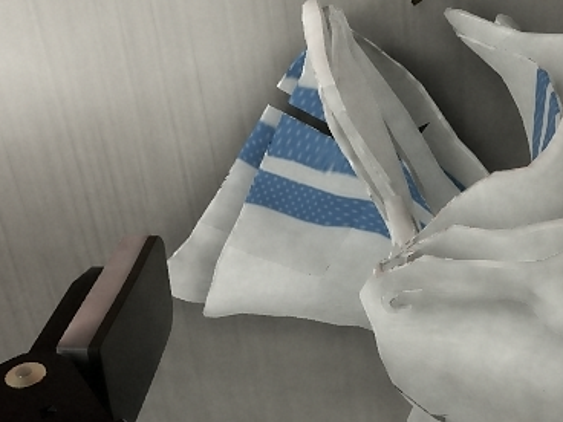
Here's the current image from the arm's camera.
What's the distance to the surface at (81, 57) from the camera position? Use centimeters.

About 23.0 cm.

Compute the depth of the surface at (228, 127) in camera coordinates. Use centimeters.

It's 23.5 cm away.

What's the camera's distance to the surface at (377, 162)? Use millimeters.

Approximately 159 mm.

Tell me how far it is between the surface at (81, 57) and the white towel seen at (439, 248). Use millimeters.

They're about 141 mm apart.

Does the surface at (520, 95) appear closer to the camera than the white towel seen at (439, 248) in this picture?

No.

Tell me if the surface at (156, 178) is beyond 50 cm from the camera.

No.

